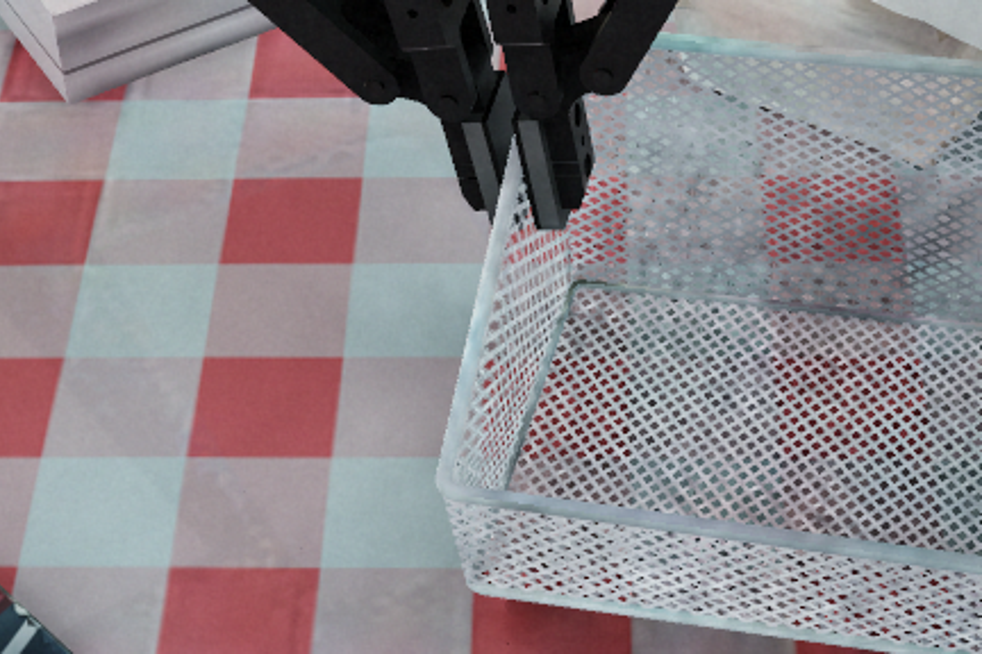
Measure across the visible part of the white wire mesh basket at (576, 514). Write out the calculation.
True size ≈ 14.9 cm
Opposite edges: (703, 626), (756, 41)
Size in pixels = √((756 - 703)² + (626 - 41)²) = 587 px
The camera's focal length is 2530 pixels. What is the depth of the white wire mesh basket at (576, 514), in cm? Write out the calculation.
Distance = focal length · true size / size in pixels = 2530 · 14.9 / 587 = 64.2 cm
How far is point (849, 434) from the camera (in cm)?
65.6
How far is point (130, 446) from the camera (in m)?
0.701
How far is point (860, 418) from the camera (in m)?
0.692
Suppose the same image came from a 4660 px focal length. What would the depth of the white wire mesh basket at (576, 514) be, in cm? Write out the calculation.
Distance = focal length · true size / size in pixels = 4660 · 14.9 / 587 = 118.3 cm
